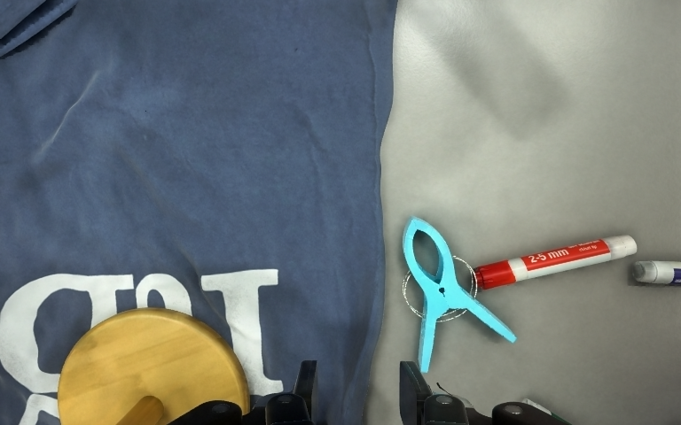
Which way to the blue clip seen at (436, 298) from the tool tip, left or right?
Right
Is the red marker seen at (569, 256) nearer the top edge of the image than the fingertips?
Yes
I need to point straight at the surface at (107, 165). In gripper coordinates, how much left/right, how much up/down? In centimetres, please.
20.0 centimetres to the left, 11.6 centimetres up
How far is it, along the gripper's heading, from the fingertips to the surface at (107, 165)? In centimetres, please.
About 16.4 centimetres
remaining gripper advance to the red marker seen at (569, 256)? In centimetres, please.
About 14.0 centimetres
